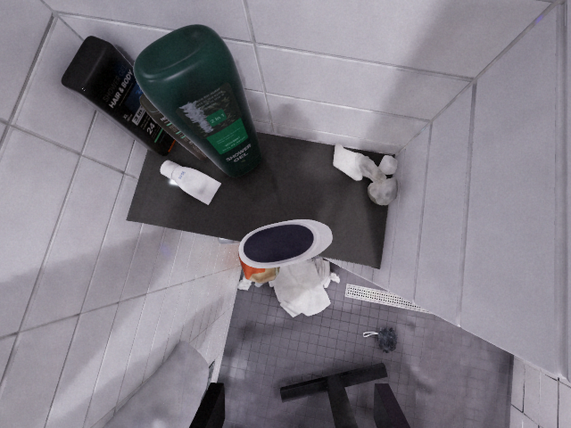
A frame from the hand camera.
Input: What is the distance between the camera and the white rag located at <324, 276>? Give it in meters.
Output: The white rag located at <324, 276> sits about 1.220 m away.
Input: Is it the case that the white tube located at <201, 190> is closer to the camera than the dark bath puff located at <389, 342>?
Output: yep
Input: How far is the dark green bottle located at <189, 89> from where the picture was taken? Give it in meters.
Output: Approximately 0.193 m.
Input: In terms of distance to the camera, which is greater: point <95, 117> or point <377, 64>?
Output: point <95, 117>
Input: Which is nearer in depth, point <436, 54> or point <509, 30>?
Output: Going with point <509, 30>.
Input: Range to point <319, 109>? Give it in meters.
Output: Somewhere near 0.313 m.
